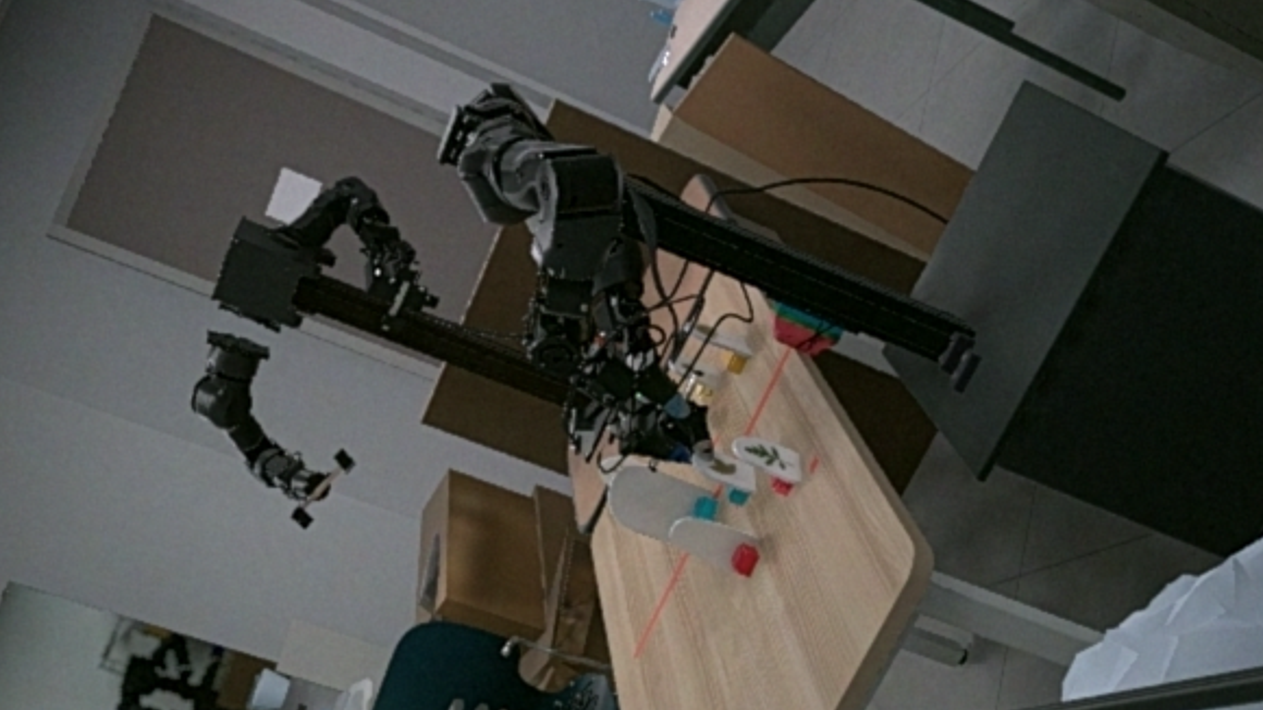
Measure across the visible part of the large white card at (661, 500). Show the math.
Actual span ≈ 9.6 cm
Edge pixels: (649, 537), (670, 474)
Span in the image = √((670 - 649)² + (537 - 474)²) = 66 px
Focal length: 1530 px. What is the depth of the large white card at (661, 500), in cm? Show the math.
Depth = focal length · actual span / span in the image = 1530 · 9.6 / 66 = 222.5 cm
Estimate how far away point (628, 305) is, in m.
2.130
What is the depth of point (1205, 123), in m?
2.786
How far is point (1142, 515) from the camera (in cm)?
205.7
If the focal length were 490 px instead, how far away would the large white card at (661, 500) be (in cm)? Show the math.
Depth = focal length · actual span / span in the image = 490 · 9.6 / 66 = 71.3 cm
